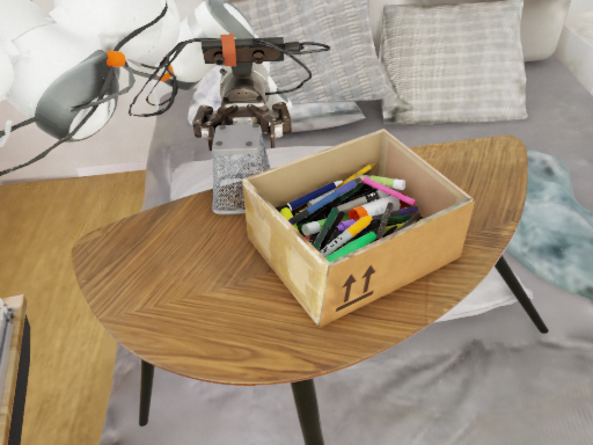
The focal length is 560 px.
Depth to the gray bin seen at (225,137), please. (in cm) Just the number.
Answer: 83
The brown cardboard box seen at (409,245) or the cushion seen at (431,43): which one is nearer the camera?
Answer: brown cardboard box
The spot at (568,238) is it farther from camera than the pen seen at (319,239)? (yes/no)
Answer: yes
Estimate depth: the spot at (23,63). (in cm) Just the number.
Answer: 62
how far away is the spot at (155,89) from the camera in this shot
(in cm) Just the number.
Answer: 248
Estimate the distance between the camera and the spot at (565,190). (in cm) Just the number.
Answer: 153
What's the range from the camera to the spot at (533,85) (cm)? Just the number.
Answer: 219
